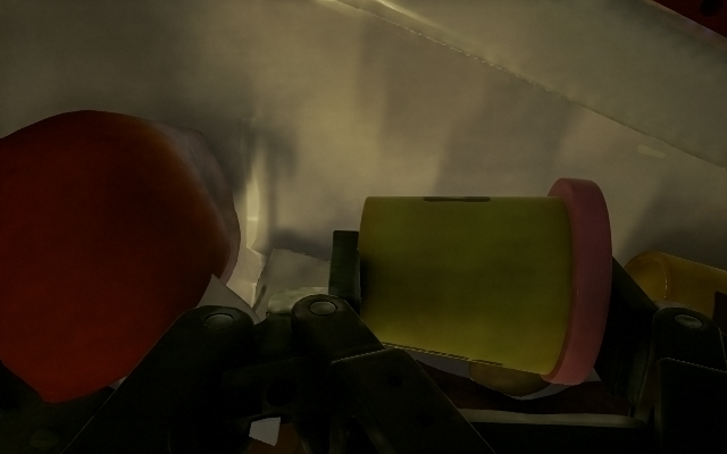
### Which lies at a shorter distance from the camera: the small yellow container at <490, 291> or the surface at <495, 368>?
the small yellow container at <490, 291>

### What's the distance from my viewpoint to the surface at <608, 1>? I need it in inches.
3.3 inches

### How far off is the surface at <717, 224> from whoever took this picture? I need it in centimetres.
22.3 centimetres

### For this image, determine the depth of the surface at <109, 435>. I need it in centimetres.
8.7 centimetres

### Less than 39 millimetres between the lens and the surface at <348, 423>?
no

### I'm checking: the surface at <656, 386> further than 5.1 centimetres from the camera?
yes

